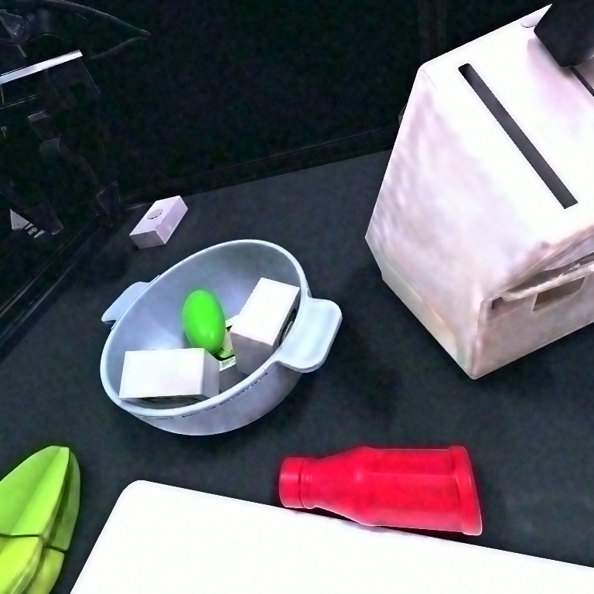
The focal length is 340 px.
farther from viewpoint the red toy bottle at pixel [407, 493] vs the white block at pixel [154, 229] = the white block
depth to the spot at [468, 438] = 153 mm
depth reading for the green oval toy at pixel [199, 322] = 194 mm
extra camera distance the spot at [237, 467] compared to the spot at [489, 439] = 27 mm
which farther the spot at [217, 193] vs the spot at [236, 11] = the spot at [217, 193]
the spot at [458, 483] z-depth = 119 mm
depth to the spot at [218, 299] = 247 mm
